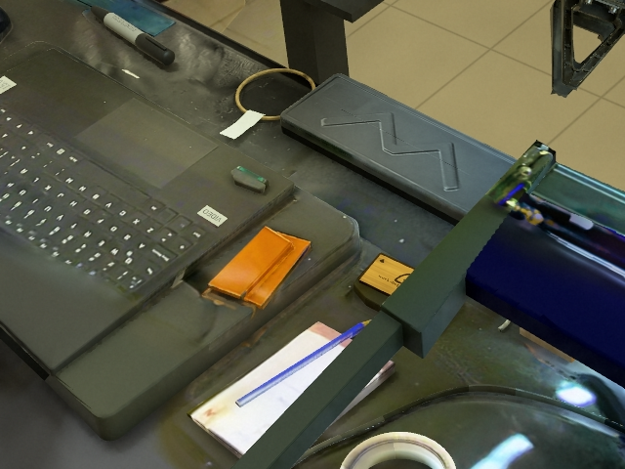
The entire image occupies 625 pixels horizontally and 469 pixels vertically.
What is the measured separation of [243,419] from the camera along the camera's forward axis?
110.5cm

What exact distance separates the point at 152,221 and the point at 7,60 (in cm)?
33.3

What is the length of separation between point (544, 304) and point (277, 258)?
332 millimetres

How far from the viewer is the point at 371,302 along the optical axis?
1.183m

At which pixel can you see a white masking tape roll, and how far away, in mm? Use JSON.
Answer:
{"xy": [375, 451], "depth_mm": 1059}

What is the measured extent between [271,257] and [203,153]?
0.158 m

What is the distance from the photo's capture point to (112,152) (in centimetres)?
131.8

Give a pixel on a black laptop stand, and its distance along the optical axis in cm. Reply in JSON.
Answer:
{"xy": [167, 356], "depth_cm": 113.4}

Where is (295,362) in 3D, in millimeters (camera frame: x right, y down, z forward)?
(-14, 105, 1144)

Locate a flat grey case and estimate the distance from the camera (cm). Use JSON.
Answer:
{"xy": [322, 116], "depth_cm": 134.8}

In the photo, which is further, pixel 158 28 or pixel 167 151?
pixel 158 28

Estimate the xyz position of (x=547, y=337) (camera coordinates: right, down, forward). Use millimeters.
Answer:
(154, 68, 916)

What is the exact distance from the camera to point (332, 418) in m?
0.892

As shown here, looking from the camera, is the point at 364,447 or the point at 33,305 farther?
the point at 33,305

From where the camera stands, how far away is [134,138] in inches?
52.40

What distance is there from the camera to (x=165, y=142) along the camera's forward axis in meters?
1.322

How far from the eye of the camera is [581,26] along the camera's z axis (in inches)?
45.43

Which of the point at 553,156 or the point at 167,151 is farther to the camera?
the point at 167,151

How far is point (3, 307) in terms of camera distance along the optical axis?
1.182m

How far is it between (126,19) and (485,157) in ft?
1.561
